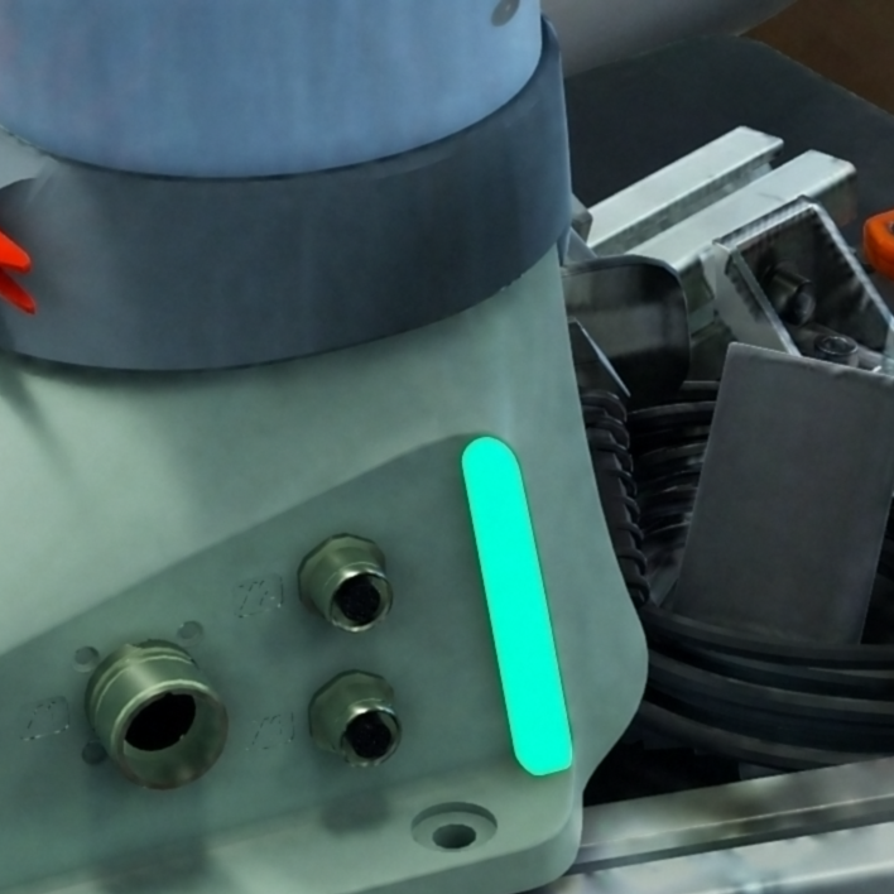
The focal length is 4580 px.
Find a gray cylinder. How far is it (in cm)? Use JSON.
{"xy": [818, 533], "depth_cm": 100.0}
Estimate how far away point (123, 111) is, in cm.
83.0
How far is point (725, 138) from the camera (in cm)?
117.5
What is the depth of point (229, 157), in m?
0.831
